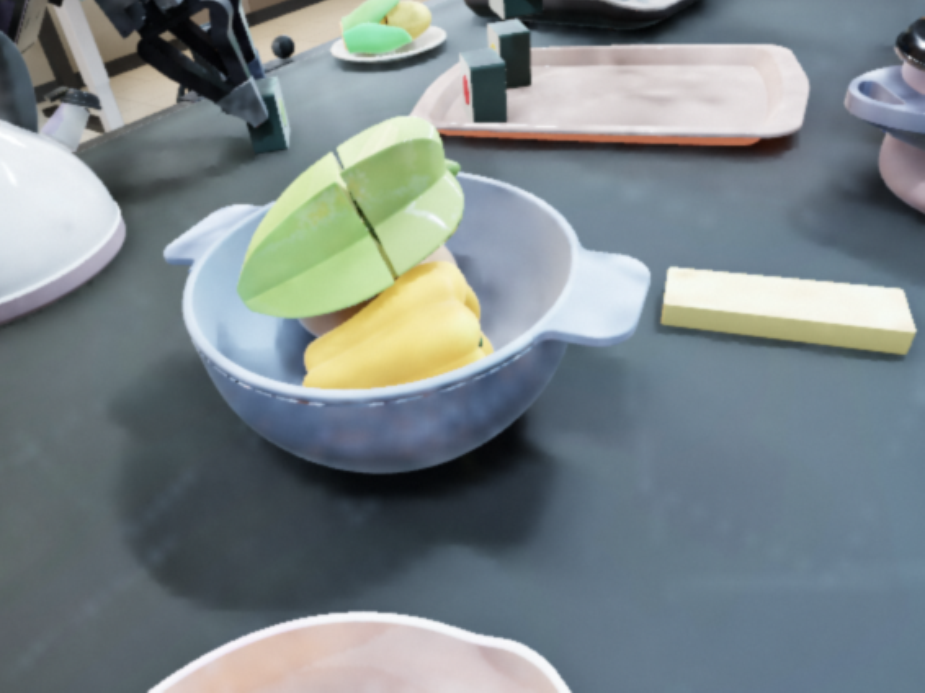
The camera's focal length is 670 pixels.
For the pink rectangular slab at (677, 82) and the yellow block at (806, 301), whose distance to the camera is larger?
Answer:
the pink rectangular slab
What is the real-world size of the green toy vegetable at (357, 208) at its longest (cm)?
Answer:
7.4 cm
